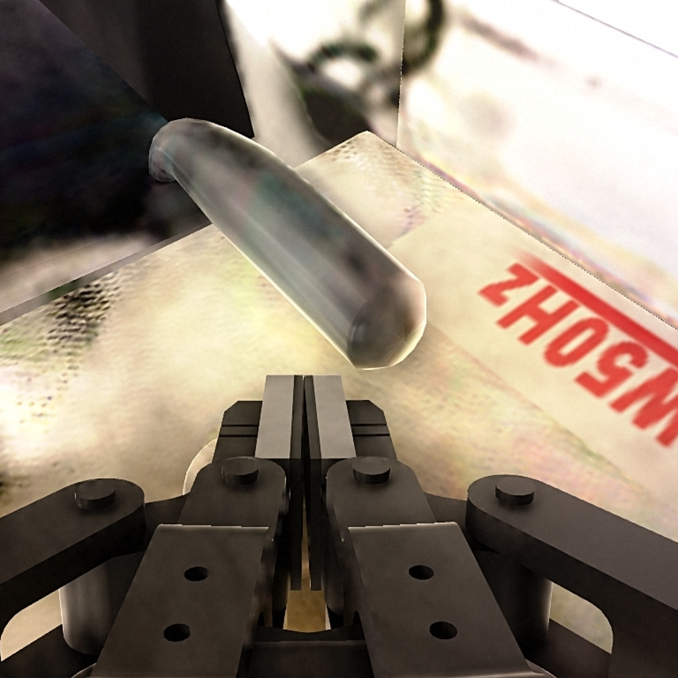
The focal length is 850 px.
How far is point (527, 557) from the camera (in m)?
0.101
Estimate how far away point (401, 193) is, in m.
0.228
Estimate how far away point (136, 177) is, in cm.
22.1
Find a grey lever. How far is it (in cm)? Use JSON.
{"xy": [356, 267], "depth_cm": 15.9}
